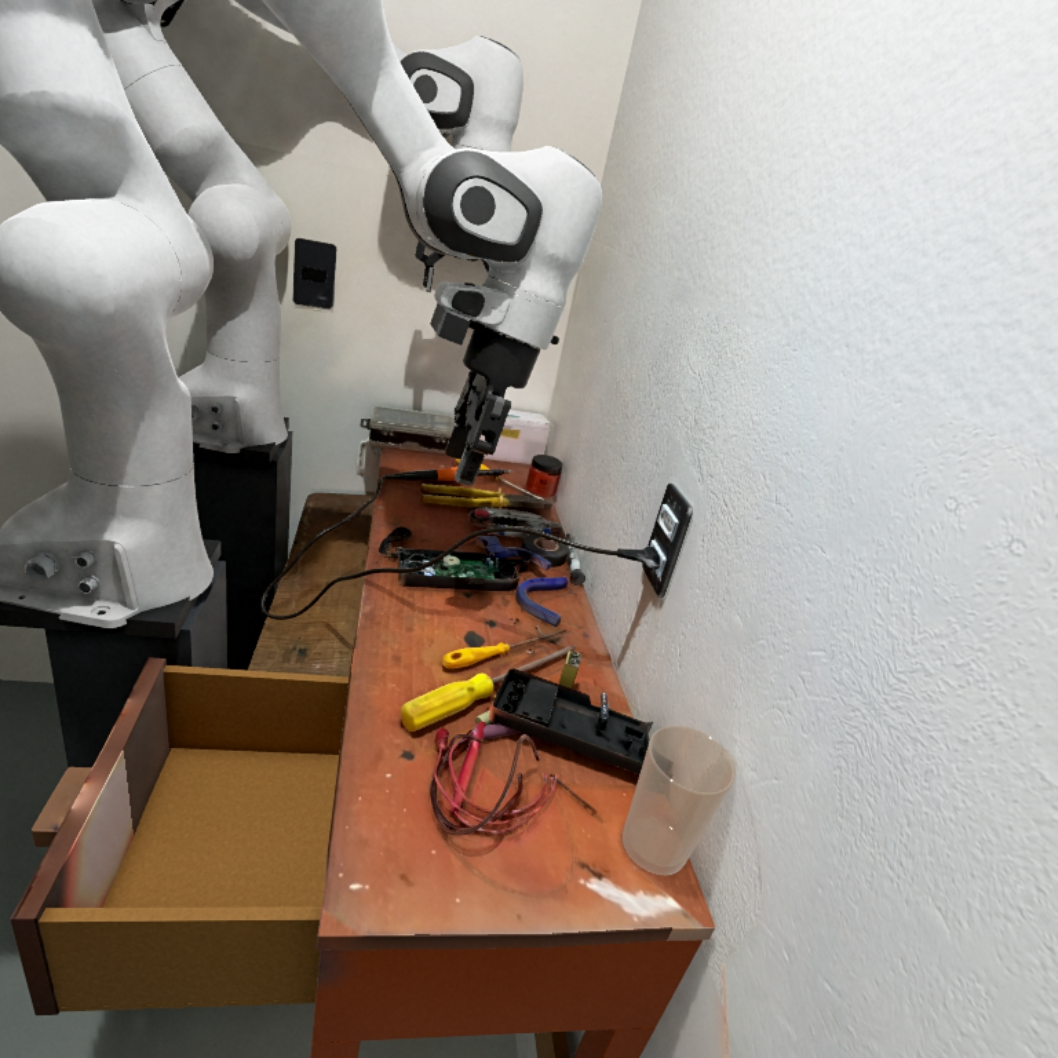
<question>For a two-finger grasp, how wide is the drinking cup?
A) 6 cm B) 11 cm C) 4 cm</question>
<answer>A</answer>
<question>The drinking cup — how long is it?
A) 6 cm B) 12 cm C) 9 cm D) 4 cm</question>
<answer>B</answer>
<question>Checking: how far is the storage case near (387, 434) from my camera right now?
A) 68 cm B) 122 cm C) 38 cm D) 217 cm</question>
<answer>B</answer>
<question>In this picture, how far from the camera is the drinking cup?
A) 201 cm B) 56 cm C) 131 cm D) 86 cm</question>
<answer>B</answer>
